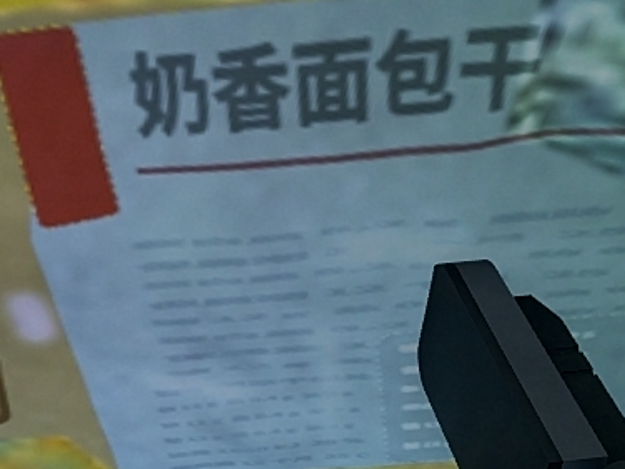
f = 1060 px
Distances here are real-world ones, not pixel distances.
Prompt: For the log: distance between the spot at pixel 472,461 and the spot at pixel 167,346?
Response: 4.6 centimetres

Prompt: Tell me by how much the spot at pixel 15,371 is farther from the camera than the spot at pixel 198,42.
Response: 3.2 centimetres farther.

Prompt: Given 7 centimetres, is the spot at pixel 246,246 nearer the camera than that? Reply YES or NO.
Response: NO

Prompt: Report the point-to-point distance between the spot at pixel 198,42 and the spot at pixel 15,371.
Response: Estimated: 6.2 centimetres.

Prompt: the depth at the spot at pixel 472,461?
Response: I'd say 13.8 centimetres.

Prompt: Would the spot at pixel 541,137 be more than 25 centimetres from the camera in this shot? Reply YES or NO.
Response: NO

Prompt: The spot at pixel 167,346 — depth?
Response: It's 15.3 centimetres away.

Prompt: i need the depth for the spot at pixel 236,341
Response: Around 15.3 centimetres.

